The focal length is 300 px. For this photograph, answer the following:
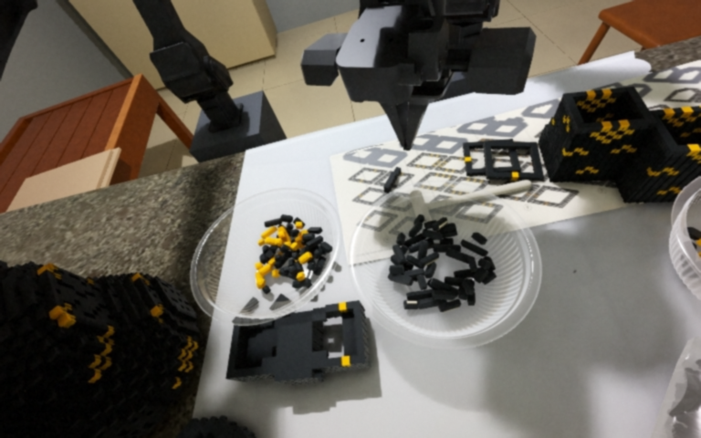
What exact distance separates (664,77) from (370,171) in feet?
1.369

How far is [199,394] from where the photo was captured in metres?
0.305

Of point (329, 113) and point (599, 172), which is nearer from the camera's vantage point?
point (599, 172)

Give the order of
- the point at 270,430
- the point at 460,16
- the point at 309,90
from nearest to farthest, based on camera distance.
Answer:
the point at 270,430 → the point at 460,16 → the point at 309,90

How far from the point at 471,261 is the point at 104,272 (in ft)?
1.632

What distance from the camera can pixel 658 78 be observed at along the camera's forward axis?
0.401 meters

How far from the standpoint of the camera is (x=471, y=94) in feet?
1.535

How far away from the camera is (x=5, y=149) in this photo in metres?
1.308

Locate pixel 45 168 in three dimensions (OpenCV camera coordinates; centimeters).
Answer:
(-117.9, -19.6, 114.0)

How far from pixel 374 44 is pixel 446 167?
23.9 cm

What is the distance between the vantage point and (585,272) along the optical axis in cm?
29.0

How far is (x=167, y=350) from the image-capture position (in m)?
0.285

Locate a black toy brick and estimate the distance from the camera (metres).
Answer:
(455, 281), 0.299 metres

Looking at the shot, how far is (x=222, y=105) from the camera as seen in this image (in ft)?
1.760

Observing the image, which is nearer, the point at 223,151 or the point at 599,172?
the point at 599,172

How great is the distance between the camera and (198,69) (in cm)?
45.4

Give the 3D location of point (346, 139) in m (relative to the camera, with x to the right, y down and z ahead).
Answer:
(-0.007, -0.128, 0.474)

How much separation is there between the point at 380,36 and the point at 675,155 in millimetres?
281
